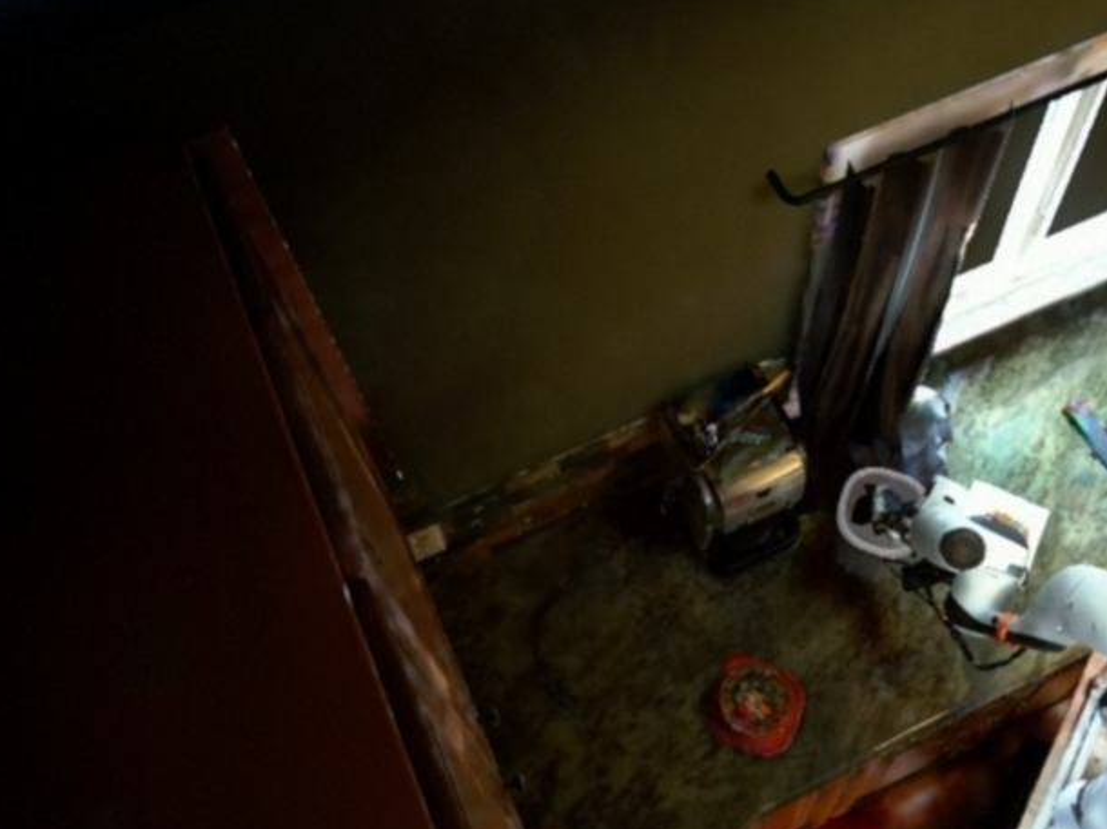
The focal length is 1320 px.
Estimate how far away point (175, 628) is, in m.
1.050
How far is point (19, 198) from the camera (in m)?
1.257
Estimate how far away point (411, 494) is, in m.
2.153
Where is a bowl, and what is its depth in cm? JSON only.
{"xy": [754, 679], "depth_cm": 236.1}
